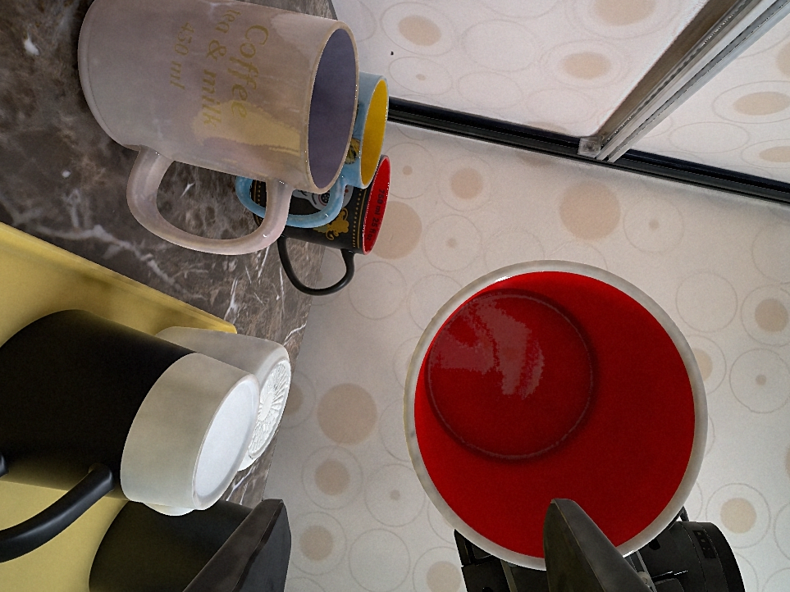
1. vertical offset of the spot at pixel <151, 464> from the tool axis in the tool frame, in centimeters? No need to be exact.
down: 7
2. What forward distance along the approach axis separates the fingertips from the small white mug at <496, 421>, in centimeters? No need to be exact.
9
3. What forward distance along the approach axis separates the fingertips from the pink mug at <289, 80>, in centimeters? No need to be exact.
15
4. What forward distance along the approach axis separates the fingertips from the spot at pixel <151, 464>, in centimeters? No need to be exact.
8
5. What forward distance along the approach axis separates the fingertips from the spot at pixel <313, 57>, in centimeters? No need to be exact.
15
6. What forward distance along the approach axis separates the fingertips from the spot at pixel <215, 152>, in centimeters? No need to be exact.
16
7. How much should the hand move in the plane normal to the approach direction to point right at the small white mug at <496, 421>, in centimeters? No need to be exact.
right: 3, then down: 5
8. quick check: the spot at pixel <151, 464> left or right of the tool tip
left
